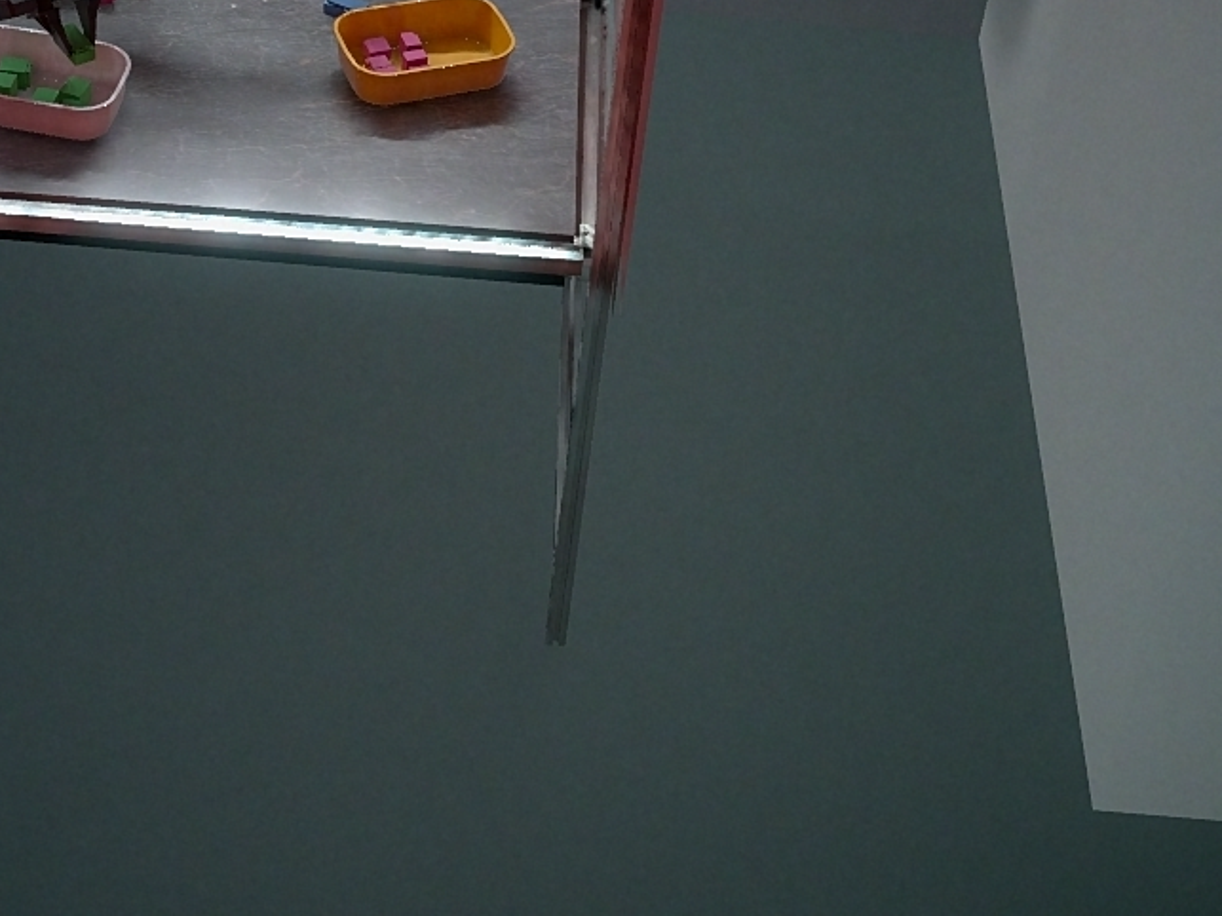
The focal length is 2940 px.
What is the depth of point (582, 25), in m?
4.403
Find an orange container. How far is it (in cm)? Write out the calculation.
Pixel: (458, 33)
Edge pixels: (340, 61), (512, 35)
Size in pixels = √((512 − 340)² + (61 − 35)²) = 174 px
Physical size ≈ 24.8 cm
Distance from the camera = focal length × physical size ÷ size in pixels = 2940 × 24.8 ÷ 174 = 419.0 cm
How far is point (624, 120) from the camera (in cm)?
376.9
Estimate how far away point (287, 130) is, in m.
4.071
